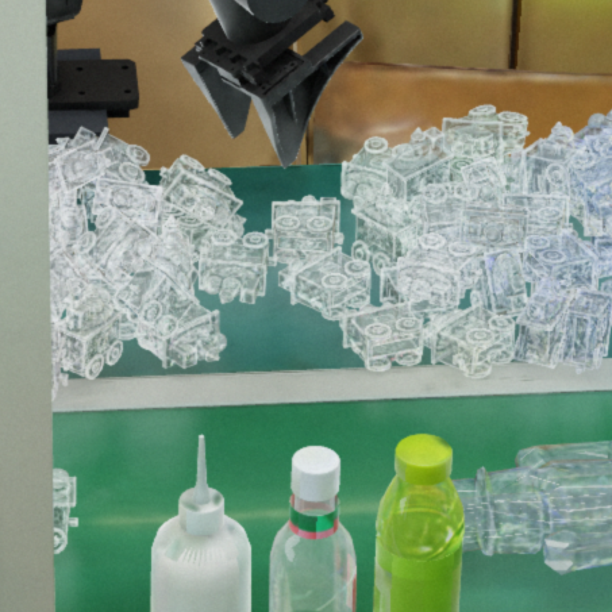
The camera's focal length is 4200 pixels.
What's the distance to the clear toy car seen at (481, 346) from the camera position?

3.30 m

What distance is point (38, 569) from the camera at?

2.92 m

How long would a straight line from the clear toy car seen at (481, 346) to the clear water bottle seen at (319, 595) be?

0.45 m

